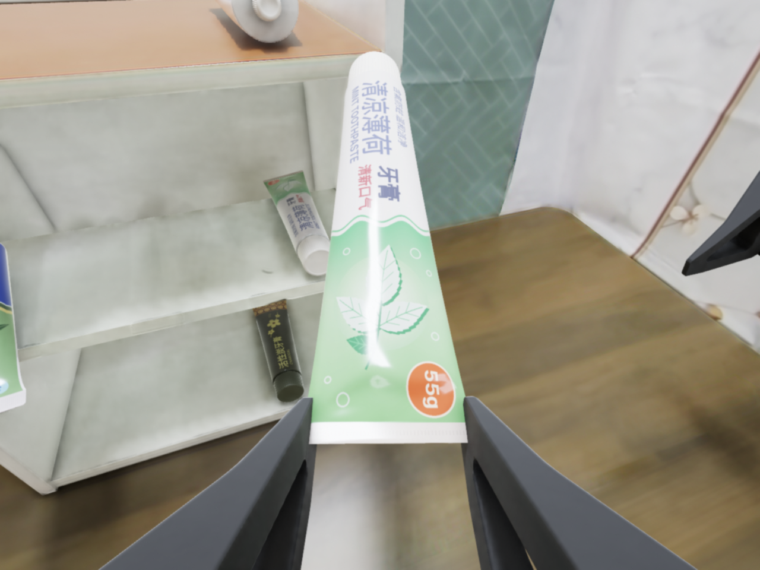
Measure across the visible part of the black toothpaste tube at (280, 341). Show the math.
Physical size ≈ 3.3 cm
Endpoints: (263, 346), (293, 338)
Size in the image = √((293 - 263)² + (346 - 338)²) = 31 px
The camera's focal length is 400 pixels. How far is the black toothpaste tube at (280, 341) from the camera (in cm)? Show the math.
Depth = focal length · physical size / size in the image = 400 · 3.3 / 31 = 42.6 cm
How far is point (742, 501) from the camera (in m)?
0.353
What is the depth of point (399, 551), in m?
0.321
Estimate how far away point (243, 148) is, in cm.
47.3
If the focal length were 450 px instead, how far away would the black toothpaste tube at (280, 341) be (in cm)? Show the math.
Depth = focal length · physical size / size in the image = 450 · 3.3 / 31 = 47.9 cm
